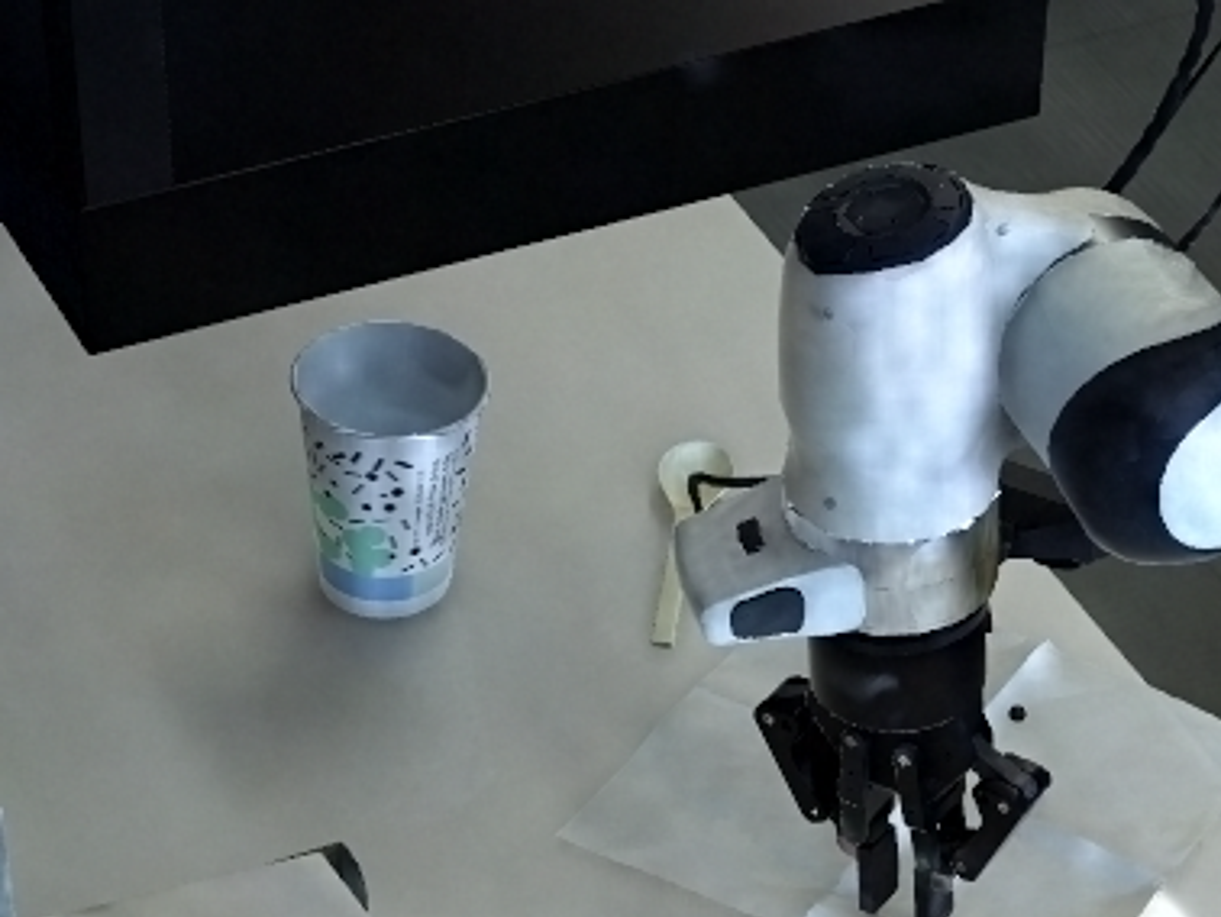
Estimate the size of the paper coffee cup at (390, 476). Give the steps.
Physical span ≈ 13.8 cm
Endpoints: (390, 320), (390, 616)
Apparent span = 616 - 320 = 296 px
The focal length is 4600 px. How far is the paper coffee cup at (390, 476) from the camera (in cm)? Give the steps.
Depth = focal length * physical span / apparent span = 4600 * 13.8 / 296 = 214.5 cm
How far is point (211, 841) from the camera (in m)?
2.027
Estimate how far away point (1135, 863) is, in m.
2.042
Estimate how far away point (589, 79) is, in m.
1.307
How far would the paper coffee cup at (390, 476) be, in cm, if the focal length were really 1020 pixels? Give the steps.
Depth = focal length * physical span / apparent span = 1020 * 13.8 / 296 = 47.6 cm
